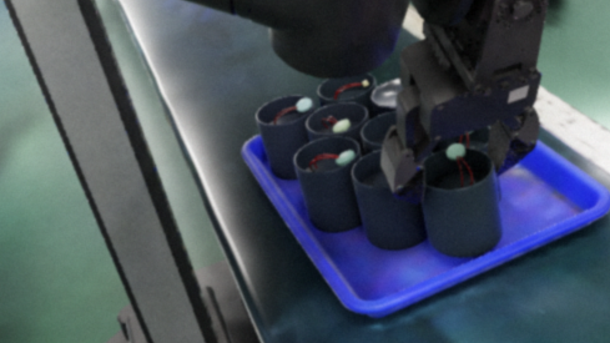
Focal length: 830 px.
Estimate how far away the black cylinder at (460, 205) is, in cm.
68.3
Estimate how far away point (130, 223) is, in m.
1.090
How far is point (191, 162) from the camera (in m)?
0.963
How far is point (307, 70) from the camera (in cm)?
46.5
